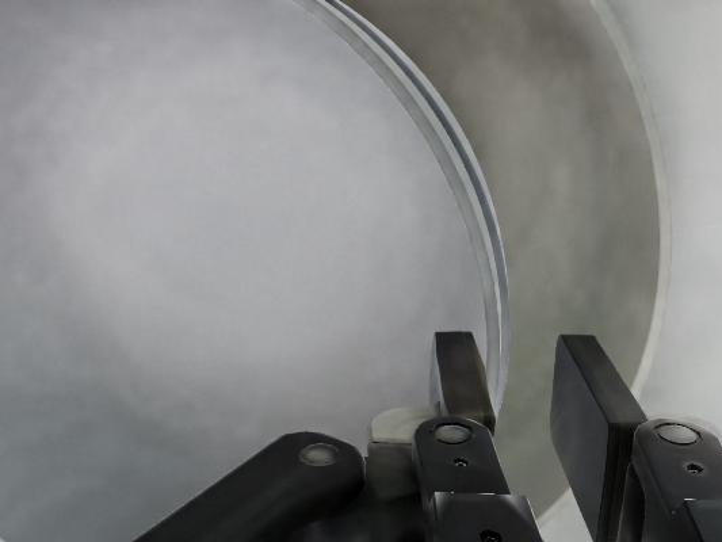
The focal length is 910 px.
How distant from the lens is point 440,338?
0.165 meters

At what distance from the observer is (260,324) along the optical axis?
276mm

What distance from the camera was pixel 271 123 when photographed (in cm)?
25.4

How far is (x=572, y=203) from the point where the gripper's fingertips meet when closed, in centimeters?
9.1

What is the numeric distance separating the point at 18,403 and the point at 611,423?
7.66 inches

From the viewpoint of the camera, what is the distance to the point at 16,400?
0.886 feet

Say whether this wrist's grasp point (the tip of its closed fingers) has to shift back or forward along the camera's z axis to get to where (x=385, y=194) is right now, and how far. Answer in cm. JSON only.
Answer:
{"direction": "forward", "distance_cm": 7.5}

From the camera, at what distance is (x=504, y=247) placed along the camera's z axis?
26.2 cm

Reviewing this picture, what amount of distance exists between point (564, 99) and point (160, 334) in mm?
141

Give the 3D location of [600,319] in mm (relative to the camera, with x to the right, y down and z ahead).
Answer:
(65, 13, 247)

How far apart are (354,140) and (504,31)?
0.049 m

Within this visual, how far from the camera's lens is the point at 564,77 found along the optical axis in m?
0.238

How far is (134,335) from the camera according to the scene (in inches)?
11.31

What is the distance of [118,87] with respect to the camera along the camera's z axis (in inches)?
10.21

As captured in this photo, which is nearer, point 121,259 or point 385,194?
point 385,194

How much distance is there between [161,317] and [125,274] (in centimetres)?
1.8

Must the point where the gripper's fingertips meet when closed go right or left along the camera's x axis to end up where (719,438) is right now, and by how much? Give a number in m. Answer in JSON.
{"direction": "right", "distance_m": 0.025}

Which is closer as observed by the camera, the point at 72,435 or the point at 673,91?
the point at 673,91

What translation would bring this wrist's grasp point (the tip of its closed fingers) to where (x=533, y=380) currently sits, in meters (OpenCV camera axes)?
(0.021, 0.010, 0.093)

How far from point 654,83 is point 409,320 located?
9.1 cm

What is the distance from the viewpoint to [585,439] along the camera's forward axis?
148 mm

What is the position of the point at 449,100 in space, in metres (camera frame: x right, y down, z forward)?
(0.025, -0.047, 0.254)

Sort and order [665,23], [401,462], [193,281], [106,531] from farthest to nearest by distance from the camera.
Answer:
[193,281] > [106,531] > [665,23] > [401,462]

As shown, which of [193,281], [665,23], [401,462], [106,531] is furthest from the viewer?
[193,281]

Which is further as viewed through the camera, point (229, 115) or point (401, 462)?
point (229, 115)

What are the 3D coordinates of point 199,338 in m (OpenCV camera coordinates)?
(-0.050, 0.021, 0.283)

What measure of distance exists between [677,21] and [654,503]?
0.522 feet
